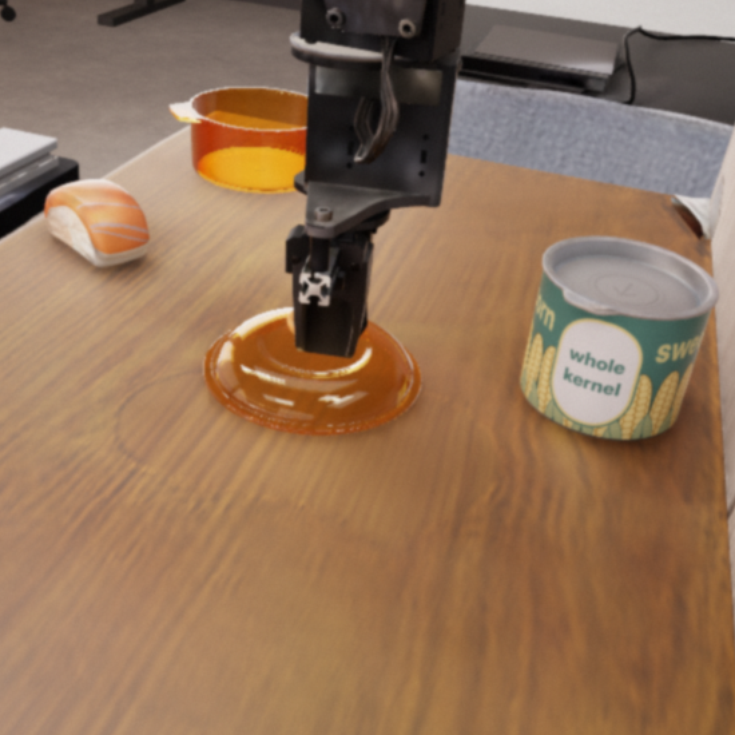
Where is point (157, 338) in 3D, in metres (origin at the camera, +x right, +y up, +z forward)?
(-0.089, 0.012, 0.396)

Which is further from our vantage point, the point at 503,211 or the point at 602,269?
the point at 503,211

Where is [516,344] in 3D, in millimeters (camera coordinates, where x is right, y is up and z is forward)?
(67, 10, 421)

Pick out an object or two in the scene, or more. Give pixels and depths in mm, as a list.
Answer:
- grey can lid [606, 266]: 380 mm
- clear orange cover [338, 394]: 347 mm

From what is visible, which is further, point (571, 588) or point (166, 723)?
point (571, 588)

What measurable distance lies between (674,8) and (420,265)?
81.1cm

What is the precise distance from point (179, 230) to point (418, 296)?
133 mm

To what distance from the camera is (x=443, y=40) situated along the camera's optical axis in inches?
11.49

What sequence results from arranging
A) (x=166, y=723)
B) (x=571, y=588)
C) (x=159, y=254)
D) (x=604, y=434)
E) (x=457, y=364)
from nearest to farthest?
1. (x=166, y=723)
2. (x=571, y=588)
3. (x=604, y=434)
4. (x=457, y=364)
5. (x=159, y=254)

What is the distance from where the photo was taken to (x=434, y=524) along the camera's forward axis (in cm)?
31.3

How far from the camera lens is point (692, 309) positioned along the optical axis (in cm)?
34.0

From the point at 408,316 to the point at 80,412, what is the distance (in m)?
0.156

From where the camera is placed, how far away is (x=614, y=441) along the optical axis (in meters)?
0.363

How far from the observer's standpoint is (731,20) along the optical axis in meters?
1.082

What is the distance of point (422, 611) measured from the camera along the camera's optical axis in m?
0.280

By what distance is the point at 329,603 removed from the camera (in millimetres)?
279

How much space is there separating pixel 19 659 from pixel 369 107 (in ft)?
0.634

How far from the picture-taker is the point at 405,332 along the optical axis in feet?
1.380
